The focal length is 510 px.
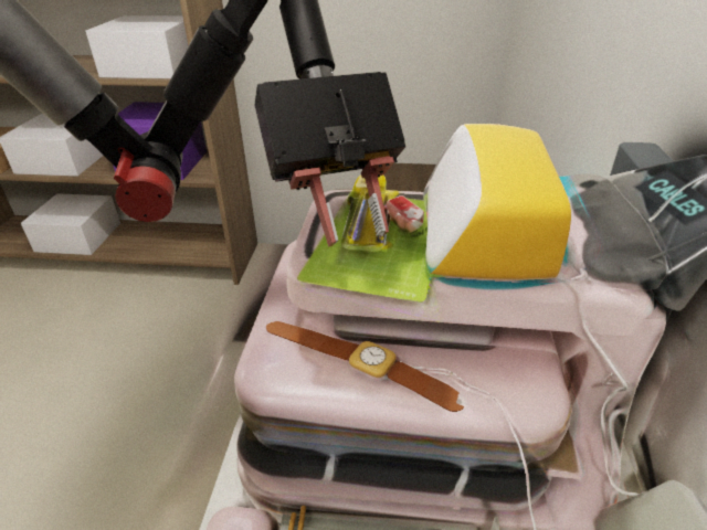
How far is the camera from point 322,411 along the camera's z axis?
555 millimetres

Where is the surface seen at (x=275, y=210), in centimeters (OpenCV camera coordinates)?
(-36.1, -25.4, 234.2)

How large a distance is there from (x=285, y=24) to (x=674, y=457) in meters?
0.694

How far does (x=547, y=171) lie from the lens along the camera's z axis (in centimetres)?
52.1

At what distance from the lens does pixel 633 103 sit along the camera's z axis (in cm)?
79.6

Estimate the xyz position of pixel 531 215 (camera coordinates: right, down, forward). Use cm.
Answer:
(16.5, -4.6, 46.8)

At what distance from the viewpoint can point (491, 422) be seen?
0.537 meters

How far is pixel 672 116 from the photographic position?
0.677m

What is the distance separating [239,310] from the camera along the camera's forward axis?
205.4cm

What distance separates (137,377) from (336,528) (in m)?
1.380

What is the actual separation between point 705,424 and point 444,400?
0.302 metres

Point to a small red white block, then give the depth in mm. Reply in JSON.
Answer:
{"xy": [398, 210], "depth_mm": 618}

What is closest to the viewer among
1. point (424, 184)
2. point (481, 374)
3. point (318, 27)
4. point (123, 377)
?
point (318, 27)

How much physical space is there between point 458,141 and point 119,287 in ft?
6.435

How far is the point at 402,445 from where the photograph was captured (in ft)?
1.882

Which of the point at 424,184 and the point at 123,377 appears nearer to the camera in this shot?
the point at 424,184

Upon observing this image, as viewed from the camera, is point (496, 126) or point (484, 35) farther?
point (484, 35)

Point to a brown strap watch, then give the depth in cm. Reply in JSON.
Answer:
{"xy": [358, 359], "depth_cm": 57.6}

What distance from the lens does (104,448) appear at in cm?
153.9
